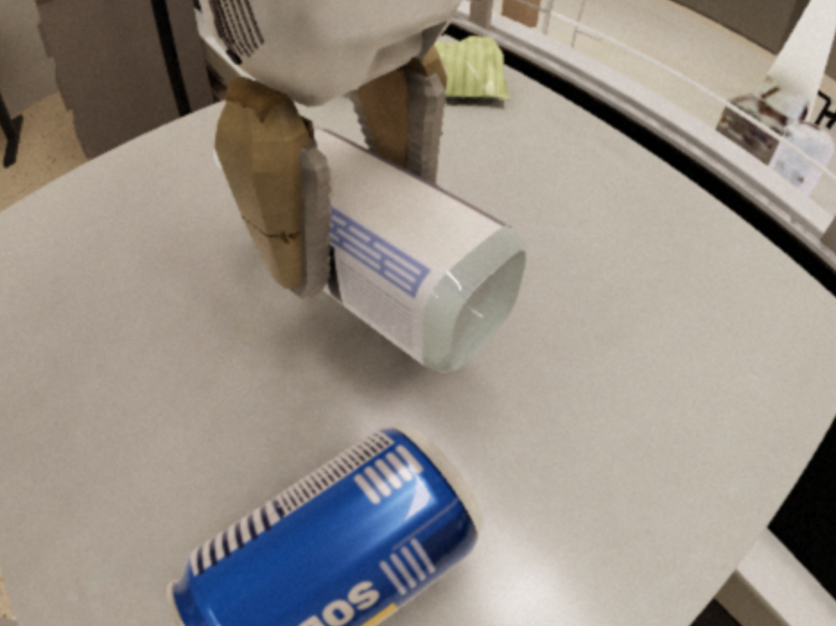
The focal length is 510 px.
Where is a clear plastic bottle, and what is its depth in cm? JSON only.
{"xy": [393, 269], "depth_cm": 19.0}
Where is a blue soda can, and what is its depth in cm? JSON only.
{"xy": [250, 616], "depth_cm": 14.2}
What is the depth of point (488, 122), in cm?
44.5
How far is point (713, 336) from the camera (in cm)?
31.5
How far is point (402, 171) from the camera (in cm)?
22.2
